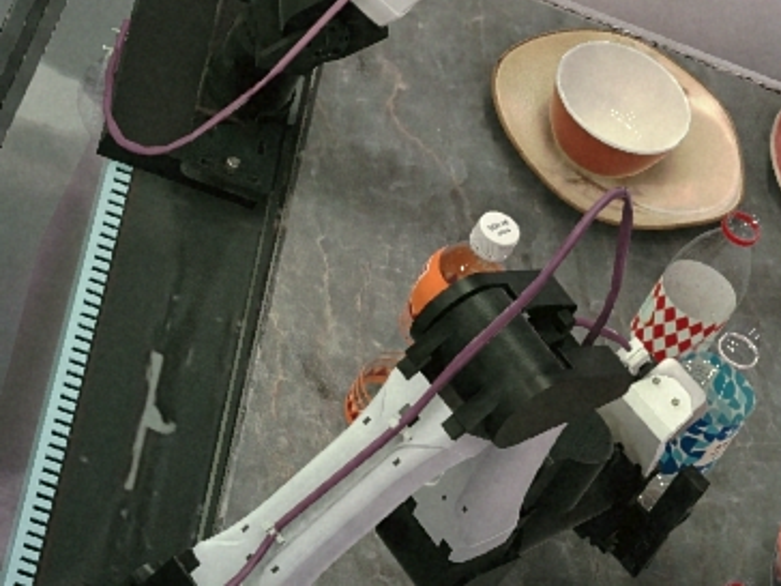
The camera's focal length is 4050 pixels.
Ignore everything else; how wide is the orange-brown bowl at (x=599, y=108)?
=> About 0.11 m.
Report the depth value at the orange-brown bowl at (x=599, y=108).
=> About 3.18 m.
